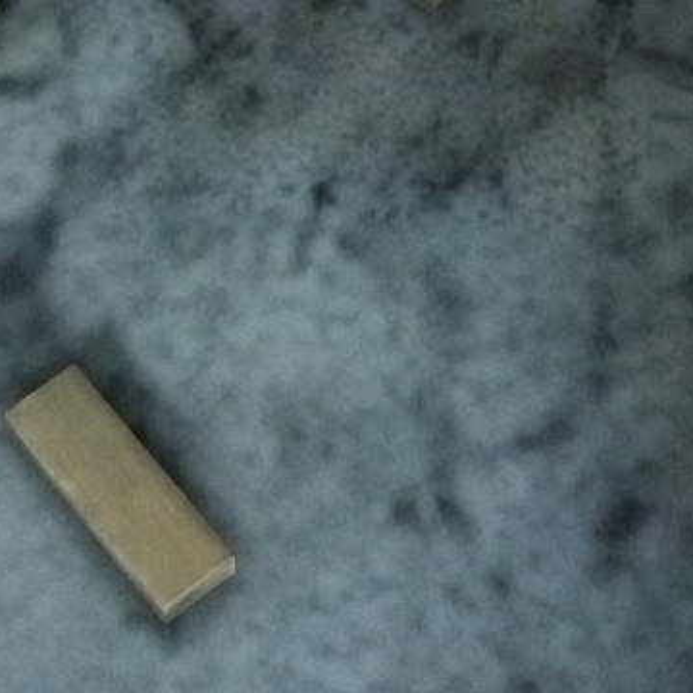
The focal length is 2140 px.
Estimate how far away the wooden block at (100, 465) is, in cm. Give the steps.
Physical span ≈ 7.7 cm
Edges: (37, 388), (204, 594)
Apparent span = √((204 − 37)² + (594 − 388)²) = 265 px
Depth = focal length × physical span ÷ apparent span = 2140 × 7.7 ÷ 265 = 62.2 cm
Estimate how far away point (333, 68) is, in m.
0.671
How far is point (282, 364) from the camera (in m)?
0.630
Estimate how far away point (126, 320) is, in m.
0.640
